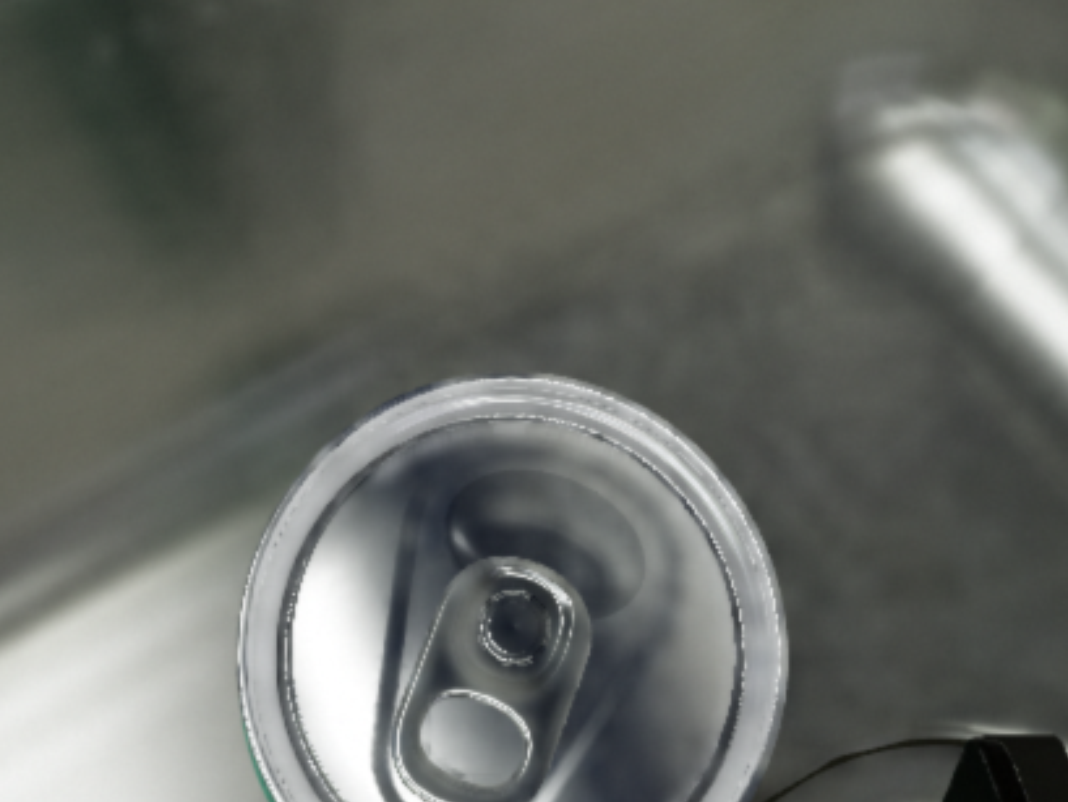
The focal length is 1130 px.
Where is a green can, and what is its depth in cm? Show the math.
Location: (557, 698)
Endpoints: (235, 643), (787, 643)
Size in the image = 787 - 235 = 552 px
Actual size ≈ 5.4 cm
Depth = focal length * actual size / size in the image = 1130 * 5.4 / 552 = 11.1 cm
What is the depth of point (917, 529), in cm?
22.2
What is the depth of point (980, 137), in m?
0.242
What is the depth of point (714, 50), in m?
0.213
